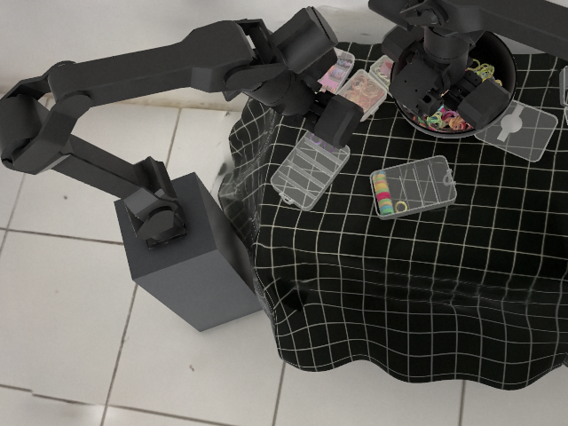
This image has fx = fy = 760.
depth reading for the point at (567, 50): 78 cm
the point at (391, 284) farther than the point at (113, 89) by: 33 cm
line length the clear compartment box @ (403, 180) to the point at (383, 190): 4 cm
